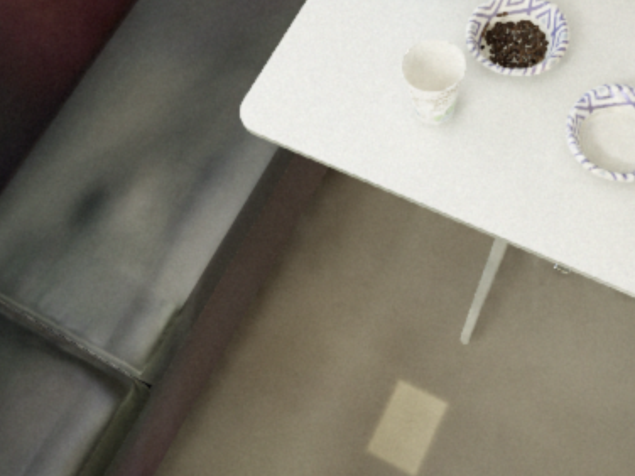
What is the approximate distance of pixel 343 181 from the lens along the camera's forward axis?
193.7 cm

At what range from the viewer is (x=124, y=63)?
1.56m

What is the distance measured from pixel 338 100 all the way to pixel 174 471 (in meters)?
1.02

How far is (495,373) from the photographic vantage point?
171.4 cm

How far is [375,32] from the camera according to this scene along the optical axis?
1189mm

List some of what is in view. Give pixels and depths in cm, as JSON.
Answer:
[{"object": "empty patterned paper bowl", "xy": [610, 142], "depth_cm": 106.1}, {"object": "paper cup", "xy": [431, 73], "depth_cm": 109.6}]

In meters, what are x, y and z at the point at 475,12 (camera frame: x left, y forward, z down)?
(-0.241, 1.130, -0.344)

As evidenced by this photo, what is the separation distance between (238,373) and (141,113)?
0.67m

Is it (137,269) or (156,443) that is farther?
(156,443)

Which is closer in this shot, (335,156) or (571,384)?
(335,156)

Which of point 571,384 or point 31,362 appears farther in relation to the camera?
point 571,384

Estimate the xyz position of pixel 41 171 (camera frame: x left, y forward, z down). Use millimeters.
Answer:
(555, 1490, -134)

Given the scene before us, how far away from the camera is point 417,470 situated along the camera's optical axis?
1.67m

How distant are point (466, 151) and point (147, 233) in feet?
2.10

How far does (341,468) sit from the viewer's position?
1.69 m

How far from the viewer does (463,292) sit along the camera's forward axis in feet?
5.87

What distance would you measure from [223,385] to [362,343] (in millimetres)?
346

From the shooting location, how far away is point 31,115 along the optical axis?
1478 mm
